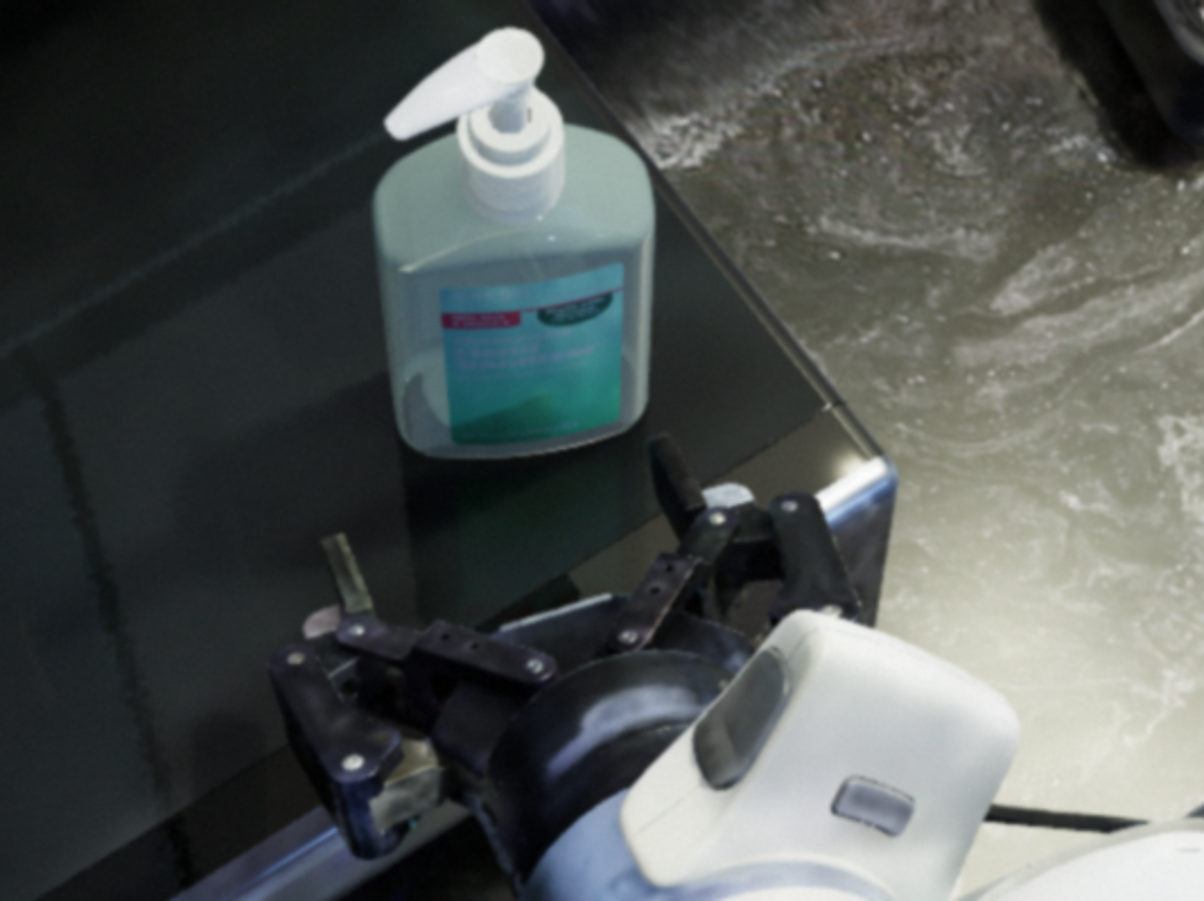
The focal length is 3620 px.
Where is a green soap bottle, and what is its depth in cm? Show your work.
Position in the image: (536, 378)
Edge pixels: (382, 305), (652, 278)
Apparent size = √((652 − 382)² + (305 − 278)²) = 271 px
Physical size ≈ 7.4 cm
Depth = focal length × physical size ÷ apparent size = 3620 × 7.4 ÷ 271 = 98.8 cm
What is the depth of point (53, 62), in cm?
113.0
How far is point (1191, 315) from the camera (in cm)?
149.3
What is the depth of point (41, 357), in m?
1.08
